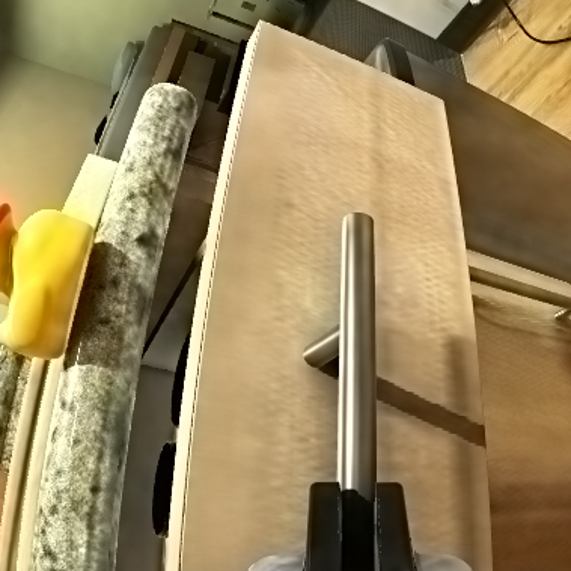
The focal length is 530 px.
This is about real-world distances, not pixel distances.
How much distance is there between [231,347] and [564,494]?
327 millimetres

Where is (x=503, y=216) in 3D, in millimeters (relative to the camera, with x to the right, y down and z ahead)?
(204, -62, 466)

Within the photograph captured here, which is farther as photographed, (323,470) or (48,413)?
(48,413)

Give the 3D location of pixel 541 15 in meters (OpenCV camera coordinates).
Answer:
(0.686, -0.720, 1.184)

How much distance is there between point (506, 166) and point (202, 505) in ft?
1.521

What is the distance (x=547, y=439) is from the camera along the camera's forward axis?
0.368m

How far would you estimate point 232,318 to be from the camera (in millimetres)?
173

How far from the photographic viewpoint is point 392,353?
0.633ft

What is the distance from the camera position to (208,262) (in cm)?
18.5

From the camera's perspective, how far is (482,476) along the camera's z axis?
18.5cm

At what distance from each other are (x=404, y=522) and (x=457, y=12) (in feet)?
5.396

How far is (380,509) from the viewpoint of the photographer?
113 mm

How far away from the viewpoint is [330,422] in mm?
171

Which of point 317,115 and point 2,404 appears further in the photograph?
point 2,404

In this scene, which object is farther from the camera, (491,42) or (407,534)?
(491,42)

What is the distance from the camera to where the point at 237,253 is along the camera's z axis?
18.4cm

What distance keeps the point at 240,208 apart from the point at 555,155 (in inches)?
19.83

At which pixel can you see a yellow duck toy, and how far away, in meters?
(35,288), 0.218 meters
